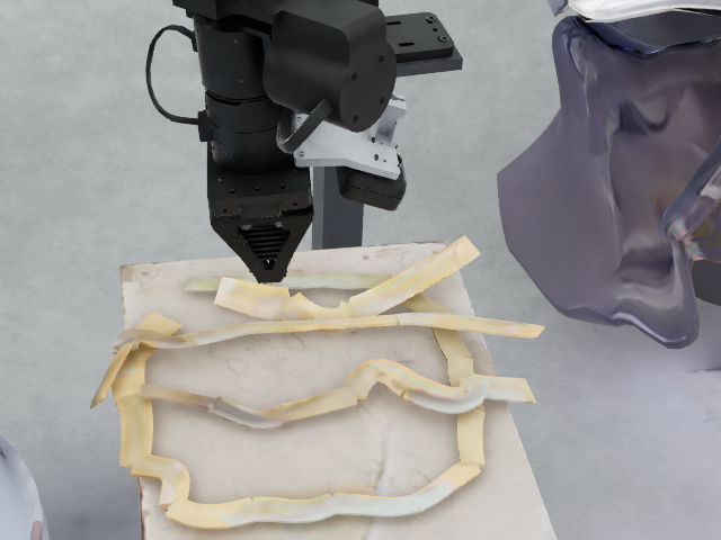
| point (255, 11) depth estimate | 85.8 centimeters |
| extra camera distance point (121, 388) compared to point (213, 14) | 16.0 centimeters |
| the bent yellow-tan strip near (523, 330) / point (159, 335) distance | 25.9 centimeters |
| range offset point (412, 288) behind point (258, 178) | 15.9 centimeters |
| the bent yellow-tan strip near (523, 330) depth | 104.4 centimeters |
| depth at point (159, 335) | 105.4 centimeters |
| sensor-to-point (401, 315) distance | 108.6 centimeters |
